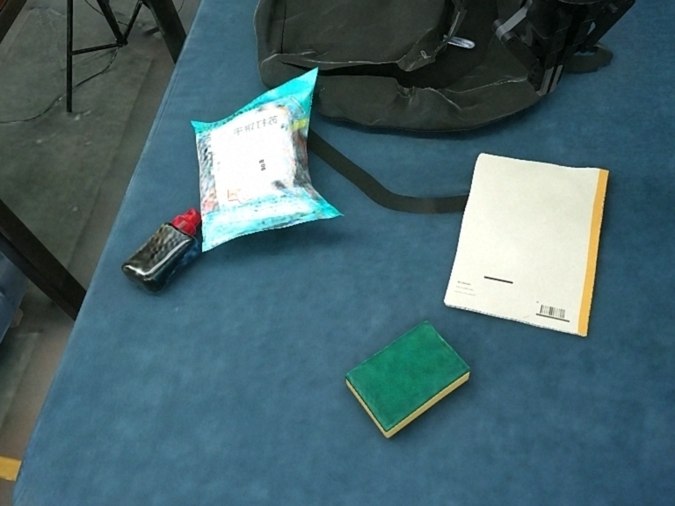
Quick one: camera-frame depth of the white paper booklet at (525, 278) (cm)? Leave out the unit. 66.7
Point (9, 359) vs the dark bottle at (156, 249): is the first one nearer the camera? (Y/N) N
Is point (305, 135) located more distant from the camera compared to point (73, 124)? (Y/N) N
